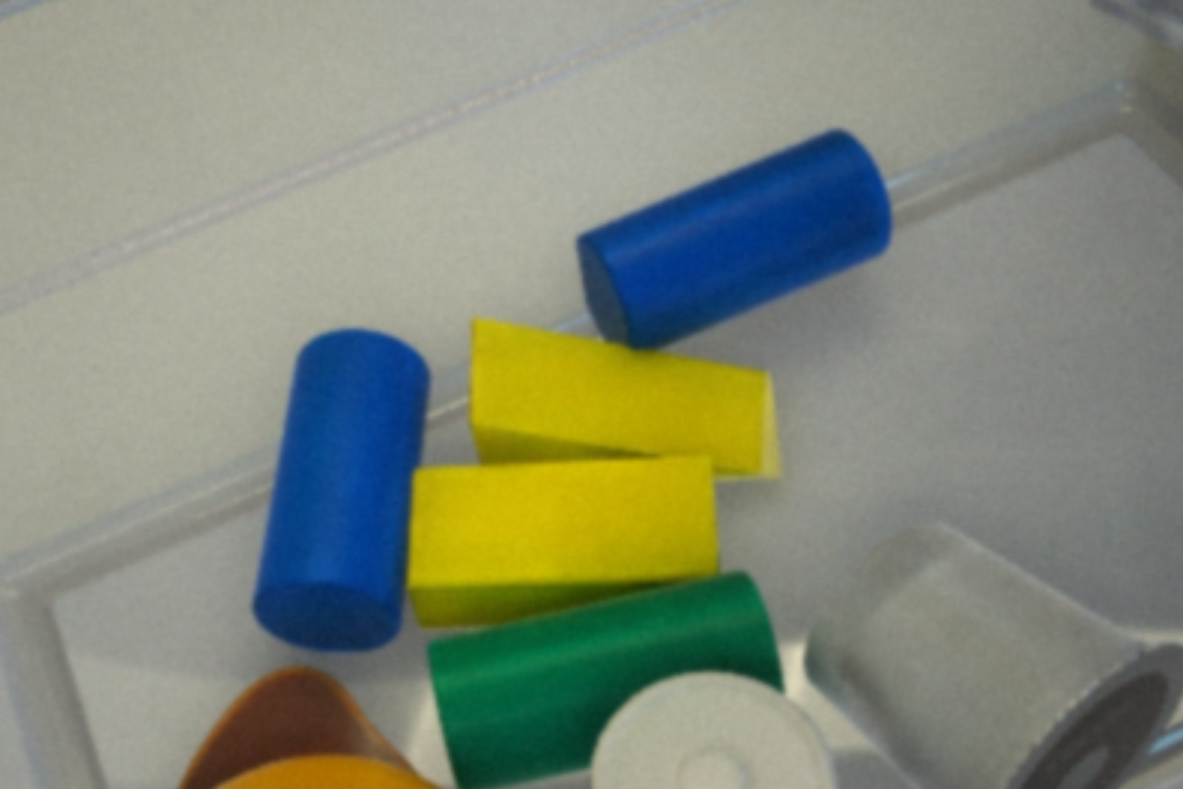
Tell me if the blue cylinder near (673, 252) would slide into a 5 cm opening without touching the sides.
Yes.
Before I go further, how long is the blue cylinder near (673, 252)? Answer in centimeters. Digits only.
6.6
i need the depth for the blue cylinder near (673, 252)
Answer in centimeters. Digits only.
30.7
